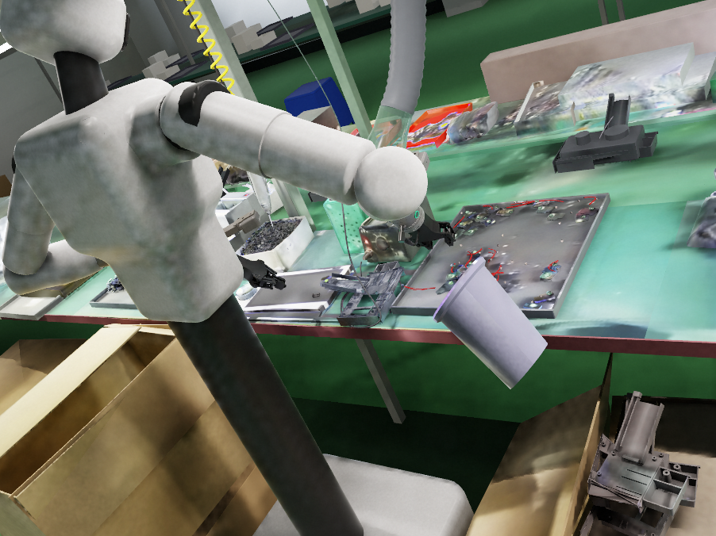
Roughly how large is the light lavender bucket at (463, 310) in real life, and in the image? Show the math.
Physical size: about 18.0 cm
Edges: (454, 284), (537, 359)
Size in pixels = sqrt((537 - 454)^2 + (359 - 284)^2) = 112 px
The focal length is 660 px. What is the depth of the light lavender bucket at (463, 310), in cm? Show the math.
Depth = focal length * physical size / size in pixels = 660 * 18.0 / 112 = 106.1 cm
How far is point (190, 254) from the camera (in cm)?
106.6
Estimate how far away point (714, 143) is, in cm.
134.3
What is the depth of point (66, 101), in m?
1.004
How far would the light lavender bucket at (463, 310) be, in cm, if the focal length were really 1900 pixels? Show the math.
Depth = focal length * physical size / size in pixels = 1900 * 18.0 / 112 = 305.4 cm
